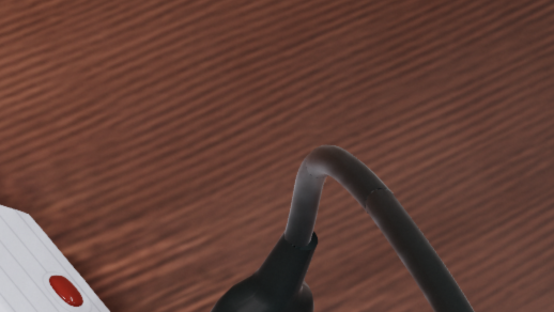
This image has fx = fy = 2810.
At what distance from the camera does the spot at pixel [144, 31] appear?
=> 54.0 cm
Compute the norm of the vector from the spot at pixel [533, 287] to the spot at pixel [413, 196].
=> 2.9 cm
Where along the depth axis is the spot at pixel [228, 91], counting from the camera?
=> 53.7 cm
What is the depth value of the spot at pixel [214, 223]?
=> 51.2 cm
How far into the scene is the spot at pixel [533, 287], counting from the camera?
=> 52.9 cm
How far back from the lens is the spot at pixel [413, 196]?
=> 53.5 cm
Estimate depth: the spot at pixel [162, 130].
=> 52.4 cm
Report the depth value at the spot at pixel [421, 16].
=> 57.1 cm
